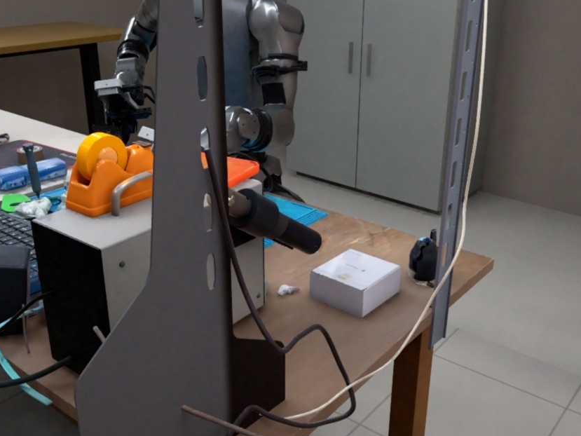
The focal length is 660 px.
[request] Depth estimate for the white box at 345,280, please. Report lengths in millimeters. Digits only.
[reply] 812
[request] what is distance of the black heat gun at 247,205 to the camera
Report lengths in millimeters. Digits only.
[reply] 675
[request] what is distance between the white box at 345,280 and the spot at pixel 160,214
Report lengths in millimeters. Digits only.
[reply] 385
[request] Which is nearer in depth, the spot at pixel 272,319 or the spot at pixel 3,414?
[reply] spot at pixel 272,319
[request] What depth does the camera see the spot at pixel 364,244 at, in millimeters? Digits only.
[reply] 996
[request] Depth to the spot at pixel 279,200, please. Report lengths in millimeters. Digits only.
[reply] 1160
